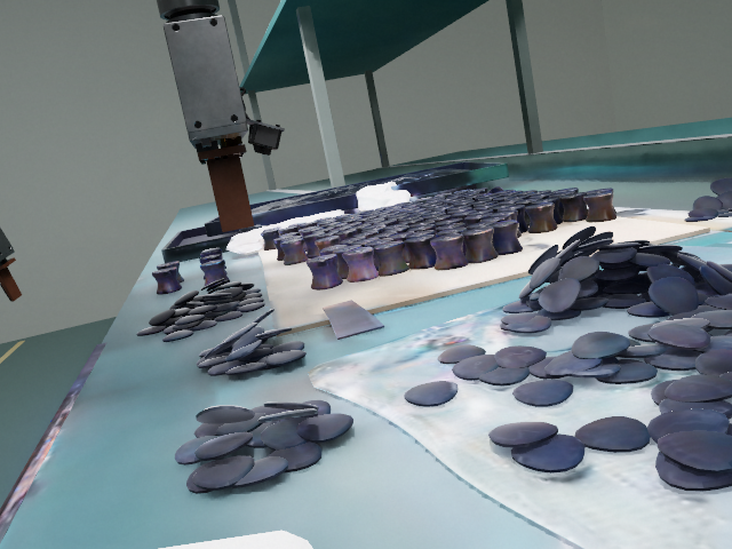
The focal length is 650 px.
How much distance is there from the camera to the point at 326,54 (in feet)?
7.490

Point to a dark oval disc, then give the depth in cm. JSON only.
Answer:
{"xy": [686, 461], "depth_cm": 15.4}

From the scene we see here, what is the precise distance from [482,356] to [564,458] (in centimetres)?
8.7

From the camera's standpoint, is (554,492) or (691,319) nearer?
(554,492)

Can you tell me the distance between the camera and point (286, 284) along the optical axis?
1.689 ft

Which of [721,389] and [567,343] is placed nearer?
[721,389]

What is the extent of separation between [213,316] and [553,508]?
1.073 ft

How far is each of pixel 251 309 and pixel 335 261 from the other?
0.226 ft

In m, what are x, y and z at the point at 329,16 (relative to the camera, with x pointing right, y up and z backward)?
(-0.093, 0.666, -1.683)

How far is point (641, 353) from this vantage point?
227 millimetres

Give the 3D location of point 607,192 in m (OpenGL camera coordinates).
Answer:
(0.193, 0.065, -0.521)

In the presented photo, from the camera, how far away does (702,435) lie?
0.539 ft

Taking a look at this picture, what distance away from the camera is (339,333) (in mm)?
347

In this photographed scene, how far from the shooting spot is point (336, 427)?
220 millimetres

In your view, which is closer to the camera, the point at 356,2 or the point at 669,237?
the point at 669,237

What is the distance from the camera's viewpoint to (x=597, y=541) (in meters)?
0.141

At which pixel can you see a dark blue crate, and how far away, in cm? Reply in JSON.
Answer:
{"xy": [452, 181], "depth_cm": 89.2}

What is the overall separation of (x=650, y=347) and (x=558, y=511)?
10.3 centimetres

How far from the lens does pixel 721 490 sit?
150 mm
